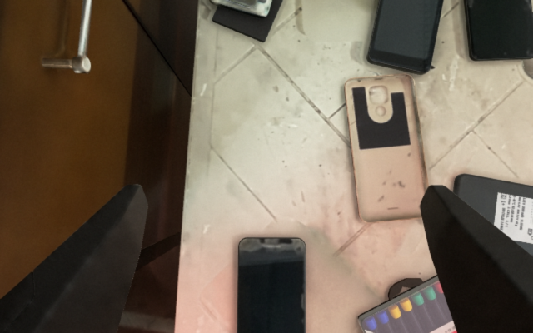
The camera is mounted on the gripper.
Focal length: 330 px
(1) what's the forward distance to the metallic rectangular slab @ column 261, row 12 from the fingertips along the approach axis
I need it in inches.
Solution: 12.5 in
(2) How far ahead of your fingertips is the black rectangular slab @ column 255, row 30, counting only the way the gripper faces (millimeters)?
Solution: 309 mm
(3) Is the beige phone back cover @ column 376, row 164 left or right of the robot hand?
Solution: Right
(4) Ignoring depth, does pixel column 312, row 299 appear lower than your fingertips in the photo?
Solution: Yes
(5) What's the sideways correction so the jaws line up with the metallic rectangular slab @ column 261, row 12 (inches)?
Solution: 0.5 in left
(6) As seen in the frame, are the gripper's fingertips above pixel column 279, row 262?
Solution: Yes
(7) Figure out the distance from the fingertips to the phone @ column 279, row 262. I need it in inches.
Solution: 10.4 in
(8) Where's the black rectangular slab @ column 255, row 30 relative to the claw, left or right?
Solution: Left
